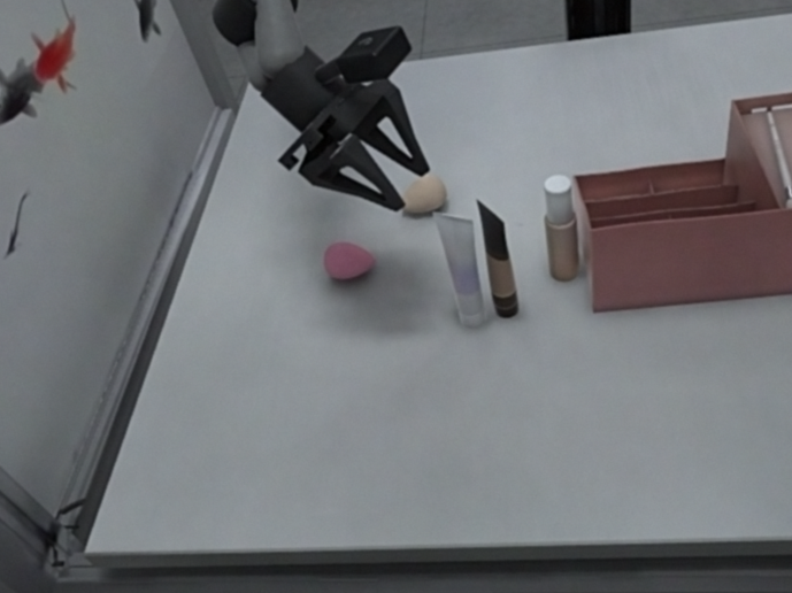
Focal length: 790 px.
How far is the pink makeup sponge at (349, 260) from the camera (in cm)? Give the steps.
Actual span: about 5.6 cm
Edge pixels: (323, 260), (375, 260)
Span in pixels = 375 - 323 = 52 px
Distance = focal length * actual span / span in pixels = 790 * 5.6 / 52 = 85.1 cm
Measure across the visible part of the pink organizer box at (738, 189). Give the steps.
Actual span: about 18.8 cm
Edge pixels: (729, 113), (753, 298)
Span in pixels = sqrt((753 - 729)^2 + (298 - 113)^2) = 187 px
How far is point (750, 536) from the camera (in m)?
0.585
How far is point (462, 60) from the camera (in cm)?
111.7
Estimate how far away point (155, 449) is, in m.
0.735
